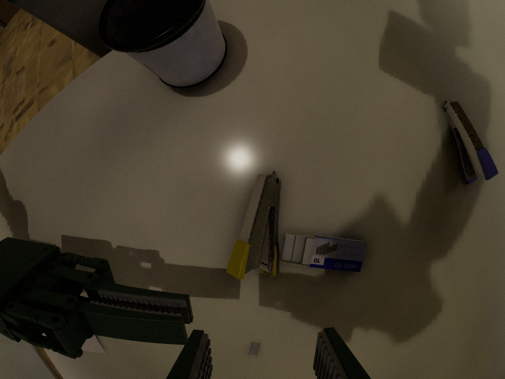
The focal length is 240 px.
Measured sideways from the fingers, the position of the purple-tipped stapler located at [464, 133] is 213 mm to the right.
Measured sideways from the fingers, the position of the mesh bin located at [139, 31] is 114 mm to the left.
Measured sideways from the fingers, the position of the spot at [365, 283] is 110 mm to the right.
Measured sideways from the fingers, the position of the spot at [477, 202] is 257 mm to the right.
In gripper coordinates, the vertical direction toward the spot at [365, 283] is down.
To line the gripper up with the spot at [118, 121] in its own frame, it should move 157 mm to the left and 147 mm up.
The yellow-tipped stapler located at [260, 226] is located 116 mm from the end effector's fingertips.
